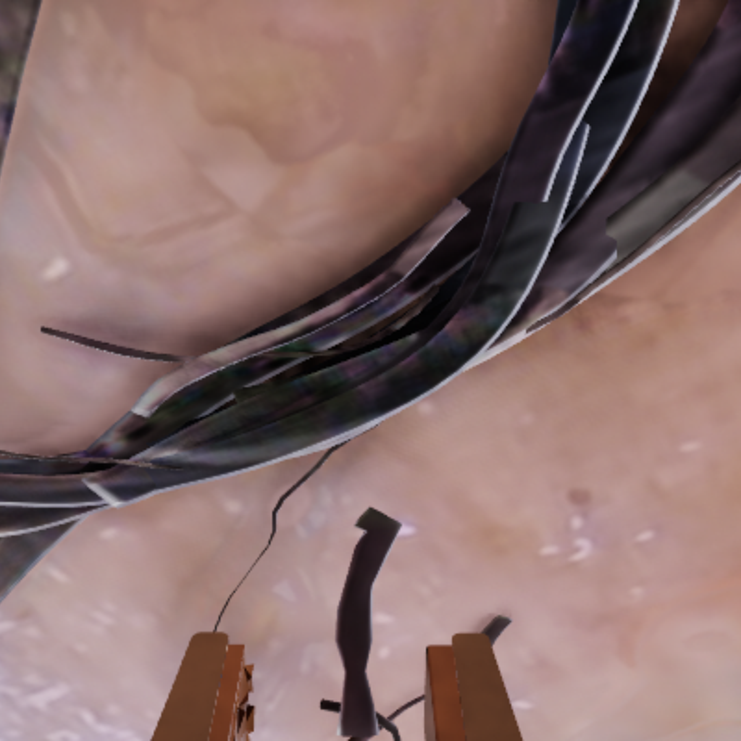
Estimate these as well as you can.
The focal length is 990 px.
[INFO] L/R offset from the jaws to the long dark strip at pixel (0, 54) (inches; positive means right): -2.4
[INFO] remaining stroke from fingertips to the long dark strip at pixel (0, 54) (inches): 3.3
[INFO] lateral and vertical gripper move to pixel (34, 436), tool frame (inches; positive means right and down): -2.9, 0.8
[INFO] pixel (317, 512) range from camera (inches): 9.9
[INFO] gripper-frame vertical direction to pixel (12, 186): up
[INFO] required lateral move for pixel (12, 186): left
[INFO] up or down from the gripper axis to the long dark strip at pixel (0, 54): up
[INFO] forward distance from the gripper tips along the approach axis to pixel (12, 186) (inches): 3.6
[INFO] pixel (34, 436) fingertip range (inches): 5.4
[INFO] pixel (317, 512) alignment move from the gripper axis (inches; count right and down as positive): -0.3, 1.8
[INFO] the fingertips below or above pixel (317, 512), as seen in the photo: below
